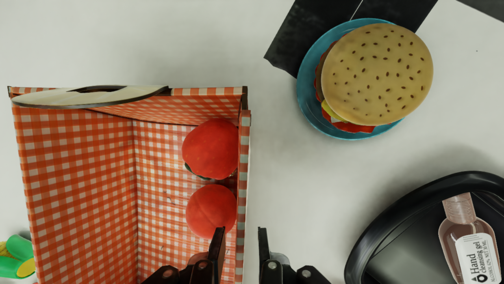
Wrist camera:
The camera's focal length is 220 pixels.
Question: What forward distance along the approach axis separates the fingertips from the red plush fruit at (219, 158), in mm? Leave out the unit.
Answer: 8

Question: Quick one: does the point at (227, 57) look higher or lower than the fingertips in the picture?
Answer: Higher

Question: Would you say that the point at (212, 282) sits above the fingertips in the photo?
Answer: No

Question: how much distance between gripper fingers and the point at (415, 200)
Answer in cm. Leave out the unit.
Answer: 14.1

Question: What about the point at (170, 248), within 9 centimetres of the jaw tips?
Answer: No

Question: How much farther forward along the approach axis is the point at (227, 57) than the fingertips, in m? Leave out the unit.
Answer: 0.074

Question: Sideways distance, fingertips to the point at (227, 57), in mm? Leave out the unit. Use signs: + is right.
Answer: -16

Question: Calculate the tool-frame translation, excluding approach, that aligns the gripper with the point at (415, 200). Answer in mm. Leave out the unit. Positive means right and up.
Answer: (138, 29)

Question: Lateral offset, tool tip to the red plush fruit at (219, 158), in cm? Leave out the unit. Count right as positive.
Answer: -1.7

